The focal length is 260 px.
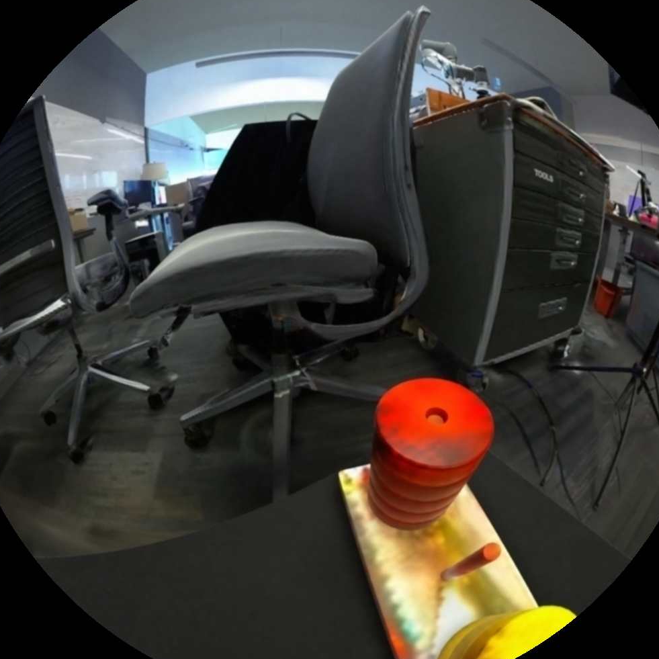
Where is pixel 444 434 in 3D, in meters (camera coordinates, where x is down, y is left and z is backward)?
(0.028, -0.031, -0.062)

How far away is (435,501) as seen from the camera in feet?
0.206

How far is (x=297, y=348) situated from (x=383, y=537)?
3.195ft

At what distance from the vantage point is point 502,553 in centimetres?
5.8

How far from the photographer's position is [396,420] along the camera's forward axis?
69 mm

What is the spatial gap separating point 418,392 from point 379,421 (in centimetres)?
1.8

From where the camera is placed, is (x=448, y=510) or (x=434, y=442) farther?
(x=448, y=510)

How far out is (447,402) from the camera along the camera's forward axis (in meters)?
0.072

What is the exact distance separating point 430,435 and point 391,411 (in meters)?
0.014

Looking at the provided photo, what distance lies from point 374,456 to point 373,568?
4.8 centimetres

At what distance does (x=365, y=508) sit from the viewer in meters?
0.089

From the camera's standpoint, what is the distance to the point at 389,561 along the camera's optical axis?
0.067 m

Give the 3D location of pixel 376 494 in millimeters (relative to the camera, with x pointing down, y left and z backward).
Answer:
(57, -16, -77)

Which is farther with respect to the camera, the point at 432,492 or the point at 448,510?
the point at 448,510

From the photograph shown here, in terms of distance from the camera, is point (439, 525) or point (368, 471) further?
point (368, 471)

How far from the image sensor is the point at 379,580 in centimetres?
6.1

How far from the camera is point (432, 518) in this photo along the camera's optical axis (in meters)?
0.073
